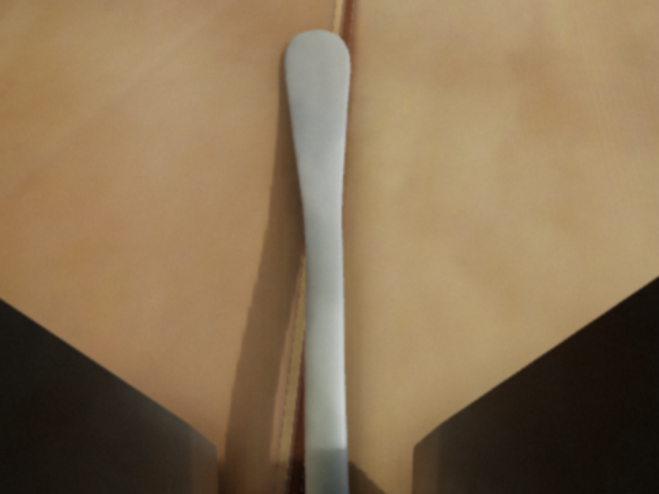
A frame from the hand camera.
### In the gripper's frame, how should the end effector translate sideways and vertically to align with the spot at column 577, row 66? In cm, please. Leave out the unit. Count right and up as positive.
(+5.9, +5.5)

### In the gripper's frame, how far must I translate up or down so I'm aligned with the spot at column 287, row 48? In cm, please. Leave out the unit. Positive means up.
+5.9

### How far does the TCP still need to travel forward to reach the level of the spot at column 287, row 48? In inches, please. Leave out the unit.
2.5

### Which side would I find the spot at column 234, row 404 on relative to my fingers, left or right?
left

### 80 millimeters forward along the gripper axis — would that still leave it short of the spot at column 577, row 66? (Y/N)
N

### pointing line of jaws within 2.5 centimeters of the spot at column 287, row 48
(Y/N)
N

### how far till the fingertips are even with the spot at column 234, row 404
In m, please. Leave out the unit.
0.012

